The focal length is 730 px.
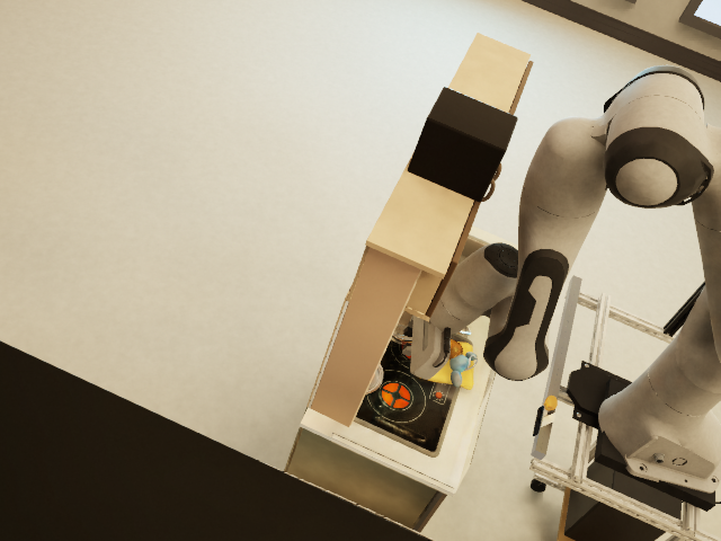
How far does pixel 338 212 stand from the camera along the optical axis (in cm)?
261.0

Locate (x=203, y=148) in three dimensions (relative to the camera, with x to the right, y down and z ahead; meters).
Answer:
(-0.571, -0.444, 2.663)

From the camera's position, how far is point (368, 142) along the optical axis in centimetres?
292.5

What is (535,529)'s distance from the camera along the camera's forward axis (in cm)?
196.8

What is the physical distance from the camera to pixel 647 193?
2.780 feet

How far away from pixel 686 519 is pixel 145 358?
1.401m

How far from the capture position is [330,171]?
274.8cm

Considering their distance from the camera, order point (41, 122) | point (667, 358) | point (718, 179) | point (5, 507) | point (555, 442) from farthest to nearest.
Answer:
point (41, 122), point (555, 442), point (667, 358), point (718, 179), point (5, 507)

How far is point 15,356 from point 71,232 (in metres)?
1.404

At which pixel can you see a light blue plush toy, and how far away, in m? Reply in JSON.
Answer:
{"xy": [455, 360], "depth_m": 1.356}

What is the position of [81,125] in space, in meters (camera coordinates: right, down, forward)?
(-0.985, -0.511, 2.587)

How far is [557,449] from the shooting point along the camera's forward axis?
215.8 cm

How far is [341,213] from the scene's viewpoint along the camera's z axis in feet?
8.563

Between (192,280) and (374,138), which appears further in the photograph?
(374,138)

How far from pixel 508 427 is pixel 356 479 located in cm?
92.7

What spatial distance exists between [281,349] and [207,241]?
0.468 m

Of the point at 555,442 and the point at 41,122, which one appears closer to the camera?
the point at 555,442

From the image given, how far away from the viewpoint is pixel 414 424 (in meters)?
1.277
